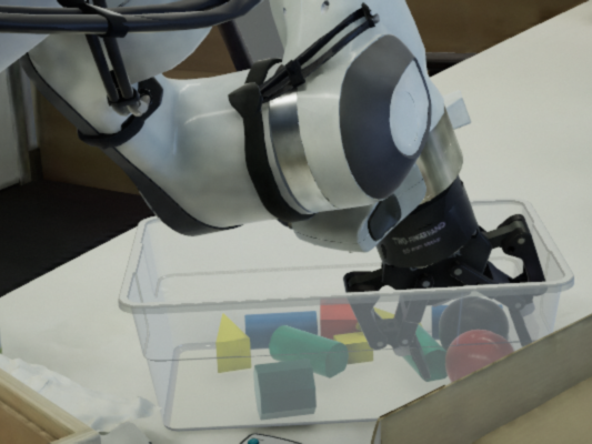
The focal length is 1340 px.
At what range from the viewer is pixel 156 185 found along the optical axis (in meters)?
0.81

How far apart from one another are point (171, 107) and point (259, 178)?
70mm

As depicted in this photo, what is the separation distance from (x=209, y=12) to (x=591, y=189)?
119.4cm

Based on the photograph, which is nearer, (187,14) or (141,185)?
(187,14)

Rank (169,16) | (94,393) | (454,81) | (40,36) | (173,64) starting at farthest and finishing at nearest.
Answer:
(454,81) → (94,393) → (173,64) → (40,36) → (169,16)

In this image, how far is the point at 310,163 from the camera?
2.559ft

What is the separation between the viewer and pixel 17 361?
0.99 metres

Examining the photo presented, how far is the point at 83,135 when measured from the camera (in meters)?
0.76

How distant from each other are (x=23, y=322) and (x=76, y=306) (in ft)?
0.17

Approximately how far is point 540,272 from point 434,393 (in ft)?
0.92

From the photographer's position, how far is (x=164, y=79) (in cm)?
80.3

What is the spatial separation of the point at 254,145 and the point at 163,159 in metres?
0.06

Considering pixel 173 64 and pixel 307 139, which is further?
pixel 307 139

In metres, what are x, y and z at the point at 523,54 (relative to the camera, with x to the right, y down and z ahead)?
(0.372, -0.273, 2.182)

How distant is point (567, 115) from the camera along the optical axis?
181.5 cm

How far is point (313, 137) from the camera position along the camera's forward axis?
30.46 inches

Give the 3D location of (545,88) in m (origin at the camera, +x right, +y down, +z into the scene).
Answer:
(0.367, -0.197, 1.966)

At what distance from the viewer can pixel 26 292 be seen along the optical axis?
4.252ft

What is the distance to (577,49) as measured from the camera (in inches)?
86.76

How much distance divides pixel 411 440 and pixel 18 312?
62.6cm

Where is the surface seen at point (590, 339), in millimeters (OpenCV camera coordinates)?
(180, 71, 815)

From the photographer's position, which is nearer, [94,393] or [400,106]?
[400,106]

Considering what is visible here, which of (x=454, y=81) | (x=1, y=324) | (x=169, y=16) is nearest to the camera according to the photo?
(x=169, y=16)
